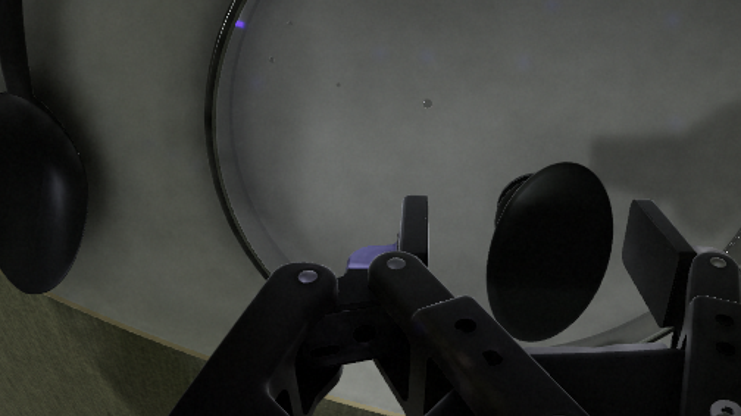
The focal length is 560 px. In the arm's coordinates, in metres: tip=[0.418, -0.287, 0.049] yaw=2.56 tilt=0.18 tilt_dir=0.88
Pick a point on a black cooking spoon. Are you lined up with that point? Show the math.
Black cooking spoon: pixel (30, 206)
Spot straight below the gripper: (524, 200)
Offset right in the image ≈ -0.215 m
Offset up in the image ≈ -0.029 m
Image right, in the arm's axes = (cos(yaw), sin(yaw)) = (cos(2.56), sin(2.56)) = (-0.836, 0.549)
Image up, in the arm's axes = (-sin(yaw), cos(yaw)) = (-0.549, -0.836)
Move = offset right · image right + offset up · image up = -0.215 · (-0.836, 0.549) + (-0.029) · (-0.549, -0.836) = (0.196, -0.094) m
Target = tip + move = (0.418, -0.287) + (0.196, -0.094) = (0.614, -0.381) m
Length of the move = √(0.196² + (-0.094)²) = 0.217 m
Lined up (within 0.02 m)? 0.217 ≥ 0.02, so no
